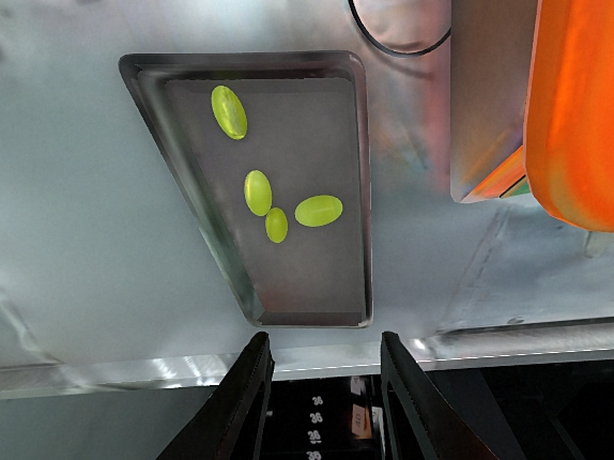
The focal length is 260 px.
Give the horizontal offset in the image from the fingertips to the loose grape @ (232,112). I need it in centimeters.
left: 5 cm
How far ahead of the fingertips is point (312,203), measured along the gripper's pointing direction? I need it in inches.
4 in
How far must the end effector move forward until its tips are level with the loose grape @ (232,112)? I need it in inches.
4 in
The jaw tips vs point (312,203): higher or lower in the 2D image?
lower
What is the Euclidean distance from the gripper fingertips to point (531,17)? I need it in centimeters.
12 cm
